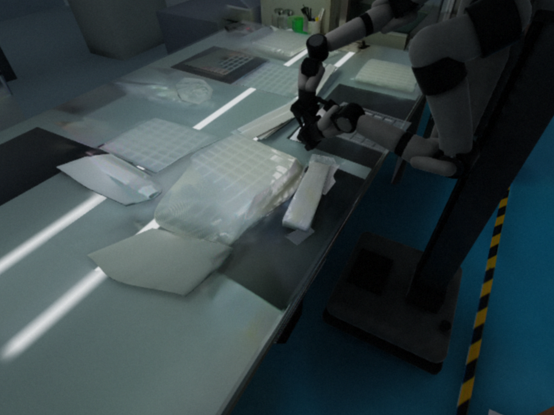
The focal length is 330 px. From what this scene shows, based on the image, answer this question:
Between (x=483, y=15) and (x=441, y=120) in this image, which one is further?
(x=441, y=120)

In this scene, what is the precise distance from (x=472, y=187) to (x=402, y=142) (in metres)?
0.27

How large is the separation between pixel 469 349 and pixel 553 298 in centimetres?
54.6

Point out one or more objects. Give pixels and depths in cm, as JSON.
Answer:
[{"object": "flat grey-green sheet", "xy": [130, 265], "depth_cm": 76.1}, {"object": "pale square grid sheet", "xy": [172, 139], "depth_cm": 112.9}, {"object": "pale folded packet", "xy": [112, 171], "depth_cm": 101.1}]

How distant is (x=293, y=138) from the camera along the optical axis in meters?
1.13

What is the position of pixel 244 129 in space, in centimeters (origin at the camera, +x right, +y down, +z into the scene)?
(-11.3, -27.3, 116.8)

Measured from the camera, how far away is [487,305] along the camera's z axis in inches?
58.97

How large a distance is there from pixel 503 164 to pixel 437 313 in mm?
688

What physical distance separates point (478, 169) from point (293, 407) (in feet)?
3.39

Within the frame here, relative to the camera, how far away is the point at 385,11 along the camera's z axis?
976 mm

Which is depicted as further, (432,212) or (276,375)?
(432,212)

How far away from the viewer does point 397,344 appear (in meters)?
1.25

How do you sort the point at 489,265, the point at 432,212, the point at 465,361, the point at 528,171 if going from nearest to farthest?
the point at 465,361 < the point at 489,265 < the point at 432,212 < the point at 528,171

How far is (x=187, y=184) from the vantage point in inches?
36.77

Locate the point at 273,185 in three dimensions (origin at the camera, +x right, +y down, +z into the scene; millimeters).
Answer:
(-8, -59, 907)

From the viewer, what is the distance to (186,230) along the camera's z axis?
2.758 ft

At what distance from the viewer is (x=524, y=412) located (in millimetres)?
1192

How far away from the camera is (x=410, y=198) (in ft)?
6.63
